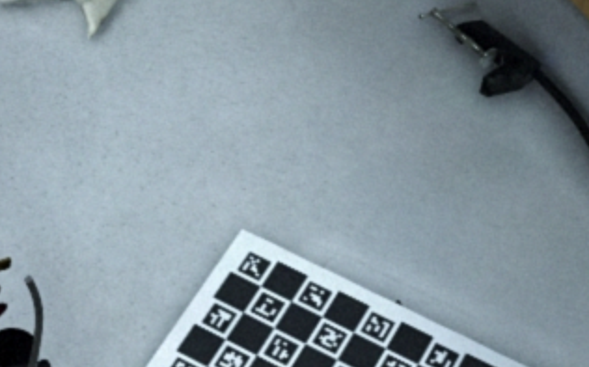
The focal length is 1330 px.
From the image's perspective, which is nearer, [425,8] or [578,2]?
[578,2]

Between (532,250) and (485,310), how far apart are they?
0.083 metres

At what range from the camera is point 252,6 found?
4.559ft

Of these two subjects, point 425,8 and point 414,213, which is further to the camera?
point 425,8

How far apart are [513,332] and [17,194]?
0.463 meters

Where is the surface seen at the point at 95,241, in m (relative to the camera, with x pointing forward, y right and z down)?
(1.187, -0.178, 0.052)

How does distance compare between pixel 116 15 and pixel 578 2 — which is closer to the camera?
pixel 578 2

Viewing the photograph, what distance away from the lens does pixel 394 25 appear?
138.7 centimetres

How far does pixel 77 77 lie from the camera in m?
1.309

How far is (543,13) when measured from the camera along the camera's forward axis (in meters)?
1.308

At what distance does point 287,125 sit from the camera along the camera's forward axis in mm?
1290

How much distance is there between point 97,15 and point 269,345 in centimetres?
42.5

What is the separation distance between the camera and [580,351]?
3.778ft

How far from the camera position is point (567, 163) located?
1286 mm

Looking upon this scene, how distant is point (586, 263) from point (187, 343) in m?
0.375

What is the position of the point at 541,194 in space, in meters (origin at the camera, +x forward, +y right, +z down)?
(1.259, 0.232, 0.011)

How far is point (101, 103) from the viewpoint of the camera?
4.233 ft
